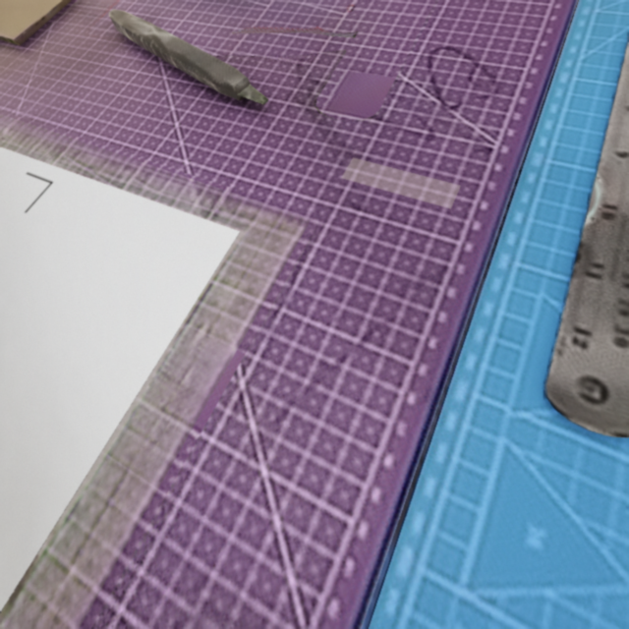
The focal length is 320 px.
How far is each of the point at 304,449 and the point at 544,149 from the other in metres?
0.148

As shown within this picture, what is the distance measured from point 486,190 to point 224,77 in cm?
13.7

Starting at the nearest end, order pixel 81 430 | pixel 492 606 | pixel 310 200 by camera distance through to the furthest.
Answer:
pixel 492 606
pixel 81 430
pixel 310 200

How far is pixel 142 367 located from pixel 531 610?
0.133 metres

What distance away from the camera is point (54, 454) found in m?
0.108

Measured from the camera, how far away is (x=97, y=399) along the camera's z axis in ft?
0.372

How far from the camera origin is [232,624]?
0.086 metres

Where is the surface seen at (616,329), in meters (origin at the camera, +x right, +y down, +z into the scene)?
(0.094, 0.005, 0.099)

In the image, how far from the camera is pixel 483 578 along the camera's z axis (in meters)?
0.083

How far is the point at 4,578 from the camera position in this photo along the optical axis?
96mm

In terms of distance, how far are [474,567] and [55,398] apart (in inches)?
5.68

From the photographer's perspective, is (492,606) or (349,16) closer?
(492,606)

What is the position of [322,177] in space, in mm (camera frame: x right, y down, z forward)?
(4, -60, 139)

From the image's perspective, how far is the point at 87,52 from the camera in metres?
0.202

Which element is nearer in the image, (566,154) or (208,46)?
(566,154)

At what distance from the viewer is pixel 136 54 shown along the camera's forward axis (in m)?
0.194

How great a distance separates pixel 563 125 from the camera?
0.132 m
